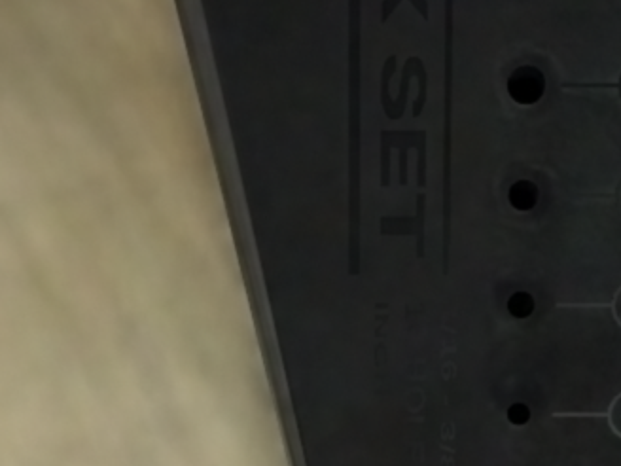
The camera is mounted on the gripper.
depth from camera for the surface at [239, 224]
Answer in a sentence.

I'd say 18.2 cm.

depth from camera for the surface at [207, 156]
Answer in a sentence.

I'd say 19.6 cm.

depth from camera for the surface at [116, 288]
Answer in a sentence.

I'd say 19.6 cm.

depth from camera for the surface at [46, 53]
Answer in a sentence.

I'd say 20.0 cm.

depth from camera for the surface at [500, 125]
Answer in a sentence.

I'd say 16.3 cm.

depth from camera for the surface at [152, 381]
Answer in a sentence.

I'd say 19.4 cm.

